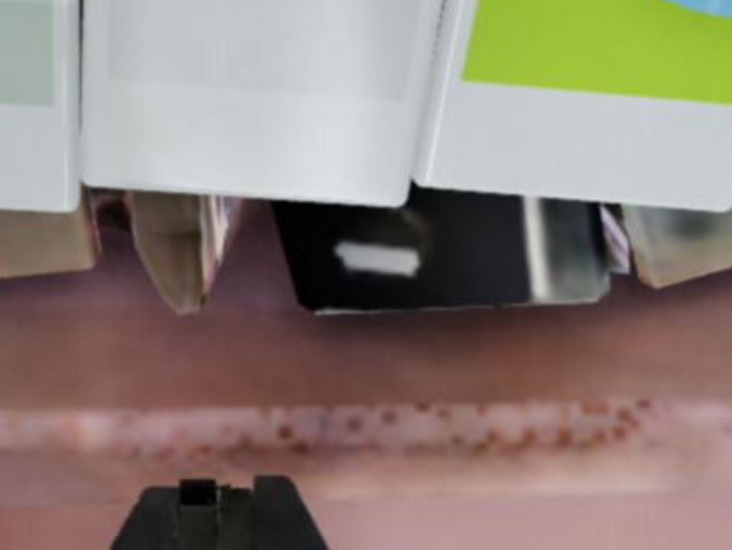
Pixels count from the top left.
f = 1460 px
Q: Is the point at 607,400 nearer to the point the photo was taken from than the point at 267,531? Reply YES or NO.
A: NO.
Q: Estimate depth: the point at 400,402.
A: ~12.9 cm.
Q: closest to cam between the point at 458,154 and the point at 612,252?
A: The point at 458,154.
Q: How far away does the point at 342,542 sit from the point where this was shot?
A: ~12.9 cm.
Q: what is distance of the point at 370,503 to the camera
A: ~12.6 cm.
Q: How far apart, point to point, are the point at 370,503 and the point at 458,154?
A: ~3.2 cm.
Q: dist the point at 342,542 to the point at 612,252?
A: ~3.6 cm.
